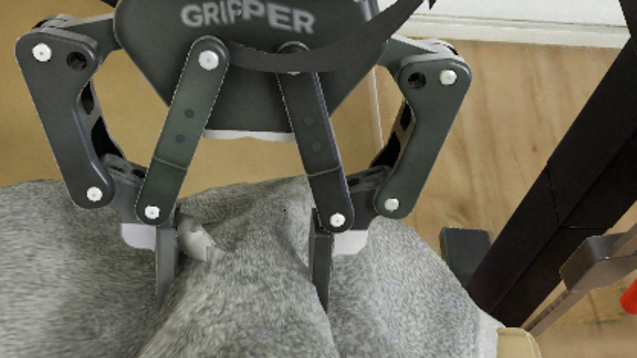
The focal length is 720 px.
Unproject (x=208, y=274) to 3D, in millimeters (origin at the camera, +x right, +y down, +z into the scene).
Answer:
(-37, 33, 248)

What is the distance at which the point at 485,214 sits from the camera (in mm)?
1242

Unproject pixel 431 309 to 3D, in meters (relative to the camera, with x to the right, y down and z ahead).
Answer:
(0.052, 0.060, 0.329)

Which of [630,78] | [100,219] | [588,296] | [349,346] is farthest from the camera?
[588,296]

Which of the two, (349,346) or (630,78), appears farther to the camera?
(630,78)

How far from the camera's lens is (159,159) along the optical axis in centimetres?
23.1

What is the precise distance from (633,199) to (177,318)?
1.754ft

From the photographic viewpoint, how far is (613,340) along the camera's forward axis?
3.694 ft

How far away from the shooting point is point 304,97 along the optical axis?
0.732 feet

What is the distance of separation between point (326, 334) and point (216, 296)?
0.04m

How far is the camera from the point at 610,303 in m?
1.16

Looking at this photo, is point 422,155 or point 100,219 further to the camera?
point 100,219

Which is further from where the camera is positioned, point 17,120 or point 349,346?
point 17,120

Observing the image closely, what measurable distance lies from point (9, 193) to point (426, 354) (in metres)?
0.19

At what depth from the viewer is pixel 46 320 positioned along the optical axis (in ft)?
0.91

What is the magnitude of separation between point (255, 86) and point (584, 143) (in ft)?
1.66

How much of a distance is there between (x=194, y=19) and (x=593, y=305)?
1.09 meters

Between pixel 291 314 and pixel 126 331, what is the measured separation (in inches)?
3.56

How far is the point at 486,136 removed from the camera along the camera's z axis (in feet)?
4.42

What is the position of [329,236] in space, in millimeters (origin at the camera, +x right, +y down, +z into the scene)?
(4, 20, 252)

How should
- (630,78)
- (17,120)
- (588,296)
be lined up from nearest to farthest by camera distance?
(630,78), (17,120), (588,296)

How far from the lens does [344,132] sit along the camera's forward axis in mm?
710

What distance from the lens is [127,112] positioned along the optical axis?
70.4cm
